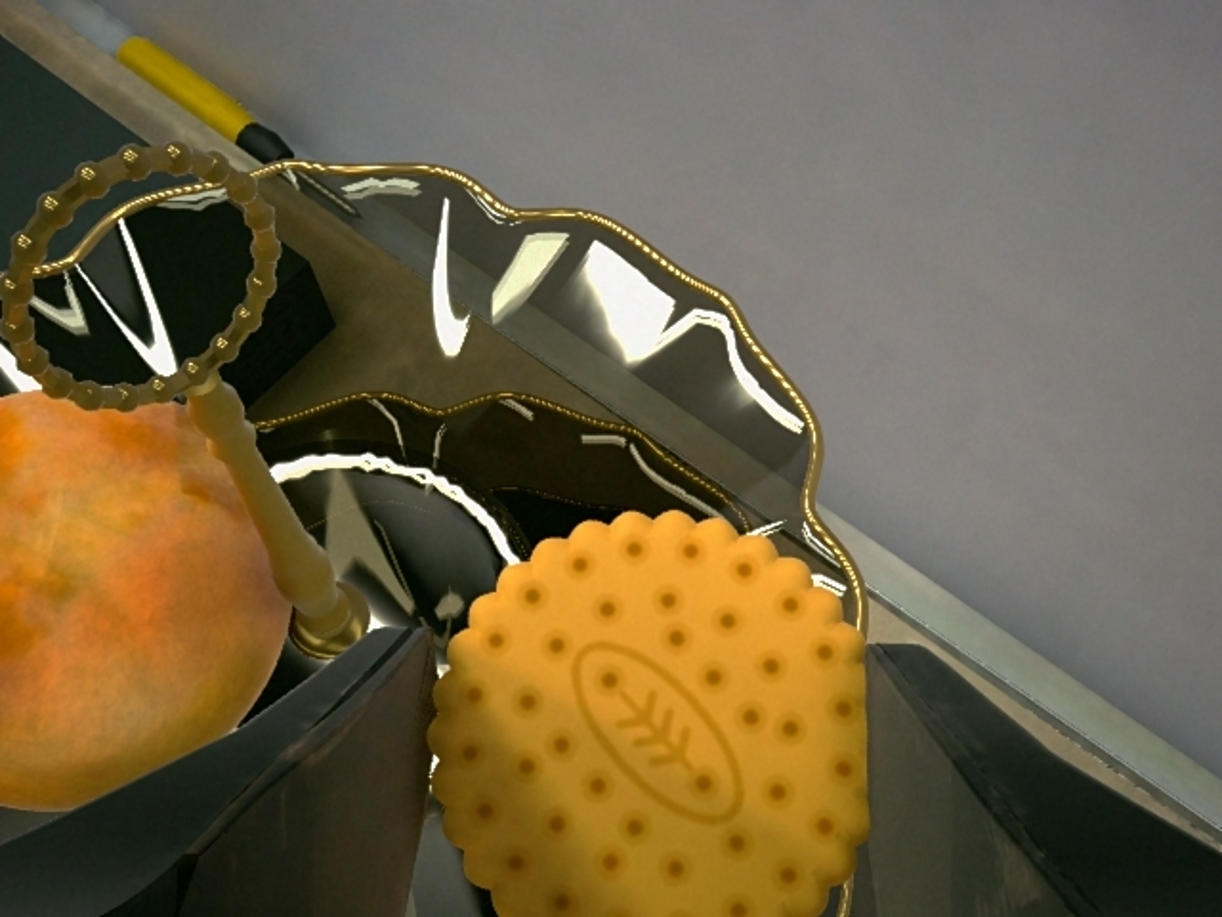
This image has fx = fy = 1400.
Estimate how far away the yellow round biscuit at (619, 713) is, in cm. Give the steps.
Actual span ≈ 4.3 cm
Opposite edges: (439, 713), (864, 713)
Span in pixels = 864 - 439 = 425 px
Distance = focal length * actual span / span in pixels = 1400 * 4.3 / 425 = 14.2 cm
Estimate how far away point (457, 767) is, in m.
0.14
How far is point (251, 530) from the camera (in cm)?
22.0
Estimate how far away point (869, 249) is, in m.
0.39
